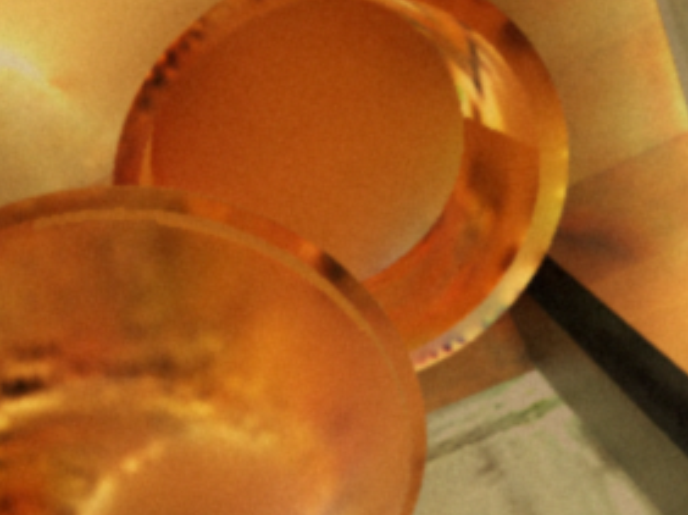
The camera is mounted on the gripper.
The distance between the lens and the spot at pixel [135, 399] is 71 mm.
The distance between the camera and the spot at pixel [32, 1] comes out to 130 mm.
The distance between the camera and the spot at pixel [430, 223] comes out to 175 mm.
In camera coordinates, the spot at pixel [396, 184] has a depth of 169 mm.
